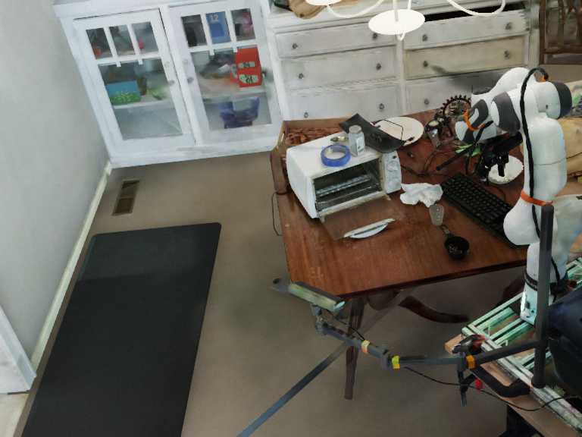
Out of the drawer near (369, 67) and pixel (559, 223), which is closer in?
(1) pixel (559, 223) (2) the drawer near (369, 67)
(1) pixel (559, 223)
Out of the cupboard door near (250, 11) and pixel (410, 227), which is closer in?
(1) pixel (410, 227) (2) the cupboard door near (250, 11)
(1) pixel (410, 227)
Out of pixel (573, 323) and pixel (226, 232), which is closer in?
(1) pixel (226, 232) (2) pixel (573, 323)
(2) pixel (573, 323)
Out of pixel (247, 319) and pixel (520, 231), which is closer in?
(1) pixel (520, 231) (2) pixel (247, 319)
(1) pixel (520, 231)
How far back from the lens is pixel (534, 187)?
(1) 0.7 feet (2) 7.1 feet (3) 1.5 feet (4) 3.2 feet
(2) 7.1 feet
Judging from the image, how far is the cupboard door near (250, 11) from the drawer near (369, 67)?
(1) 0.3 feet (2) 0.6 feet (3) 1.2 feet (4) 2.4 feet
(4) 2.4 feet
